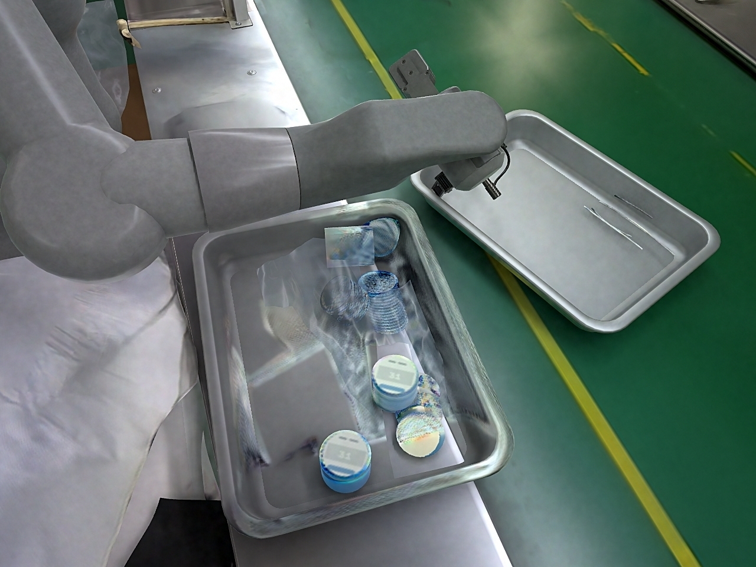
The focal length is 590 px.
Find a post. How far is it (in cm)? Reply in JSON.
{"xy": [231, 11], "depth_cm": 109.1}
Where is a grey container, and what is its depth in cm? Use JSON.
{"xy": [272, 419], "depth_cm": 61.5}
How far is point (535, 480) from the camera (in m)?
0.611
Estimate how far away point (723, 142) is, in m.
0.958
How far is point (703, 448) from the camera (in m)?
0.637
